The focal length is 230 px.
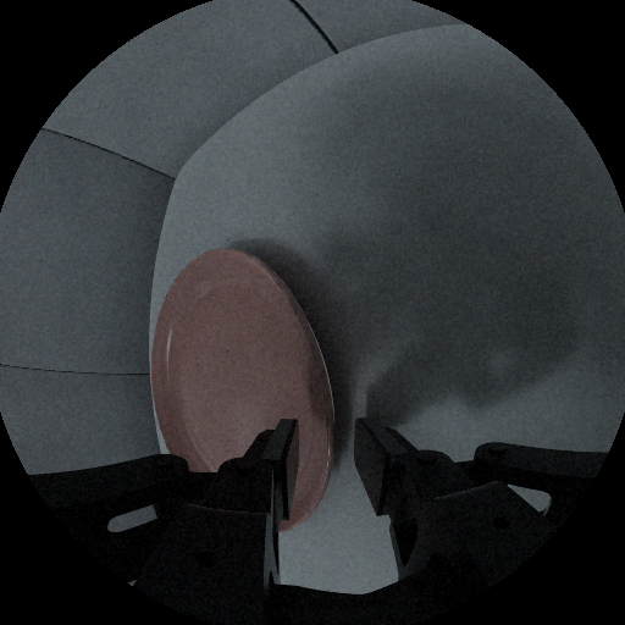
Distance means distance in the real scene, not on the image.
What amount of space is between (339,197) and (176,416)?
0.768 ft

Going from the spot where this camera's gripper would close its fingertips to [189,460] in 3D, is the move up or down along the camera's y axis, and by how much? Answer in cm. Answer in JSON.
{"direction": "down", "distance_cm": 8.6}

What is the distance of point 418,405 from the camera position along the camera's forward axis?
0.277ft

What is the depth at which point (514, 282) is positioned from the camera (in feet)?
0.220

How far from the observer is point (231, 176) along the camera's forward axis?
18.9 cm

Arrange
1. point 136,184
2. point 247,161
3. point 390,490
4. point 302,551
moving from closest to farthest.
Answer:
point 390,490 → point 302,551 → point 247,161 → point 136,184

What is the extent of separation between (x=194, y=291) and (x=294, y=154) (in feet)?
0.449

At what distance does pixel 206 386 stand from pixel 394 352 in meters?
0.141

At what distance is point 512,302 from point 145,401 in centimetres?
42.3

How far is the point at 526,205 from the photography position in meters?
0.063

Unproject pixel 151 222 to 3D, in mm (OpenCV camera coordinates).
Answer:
(-301, -168, 325)

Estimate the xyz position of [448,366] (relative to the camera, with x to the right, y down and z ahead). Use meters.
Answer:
(0.056, 0.022, 0.080)

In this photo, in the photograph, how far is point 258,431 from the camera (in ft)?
0.408

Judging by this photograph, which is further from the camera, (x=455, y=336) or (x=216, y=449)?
(x=216, y=449)

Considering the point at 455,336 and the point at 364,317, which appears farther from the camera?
the point at 364,317

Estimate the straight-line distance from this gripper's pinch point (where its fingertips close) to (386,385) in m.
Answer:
0.038

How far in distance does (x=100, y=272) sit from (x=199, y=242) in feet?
0.717

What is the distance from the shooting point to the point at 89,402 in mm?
188

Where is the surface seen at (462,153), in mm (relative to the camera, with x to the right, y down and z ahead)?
(80, -85, 80)

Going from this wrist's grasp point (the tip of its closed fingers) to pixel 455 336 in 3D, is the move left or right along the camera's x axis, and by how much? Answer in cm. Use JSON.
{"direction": "right", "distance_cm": 5.3}

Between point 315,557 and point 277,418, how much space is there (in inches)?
4.74

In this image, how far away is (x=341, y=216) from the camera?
11.6 centimetres

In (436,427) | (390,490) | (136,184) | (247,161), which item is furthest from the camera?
(136,184)

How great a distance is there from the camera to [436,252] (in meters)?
0.088

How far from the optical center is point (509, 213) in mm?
68

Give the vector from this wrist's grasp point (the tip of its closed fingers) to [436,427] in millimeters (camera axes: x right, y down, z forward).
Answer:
(47, -2, 3)

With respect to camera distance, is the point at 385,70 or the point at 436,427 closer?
the point at 436,427
